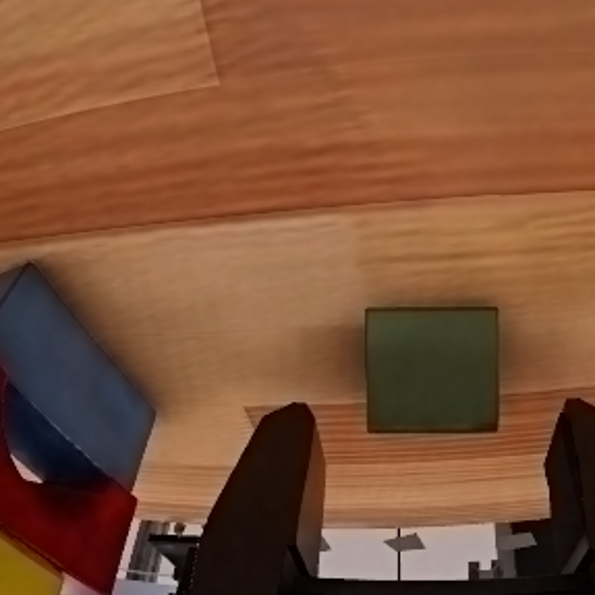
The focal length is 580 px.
the spot at (515, 459)/the blue block at (19, 326) closer to camera ... The blue block at (19, 326)
sensor-to-spot at (552, 177) distance ... 99 millimeters
distance camera to the spot at (299, 517) ... 99 millimeters
the spot at (372, 278) depth ... 122 millimeters
the spot at (197, 326) depth value ... 140 millimeters
the spot at (411, 367) observed depth ... 124 millimeters
